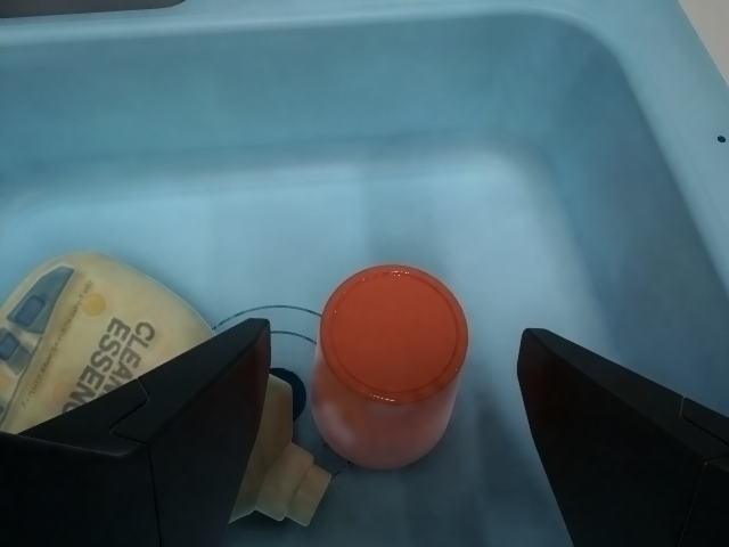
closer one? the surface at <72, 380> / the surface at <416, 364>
The closer one is the surface at <416, 364>.
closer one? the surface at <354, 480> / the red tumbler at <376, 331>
The closer one is the red tumbler at <376, 331>.
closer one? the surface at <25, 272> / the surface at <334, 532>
The closer one is the surface at <334, 532>.
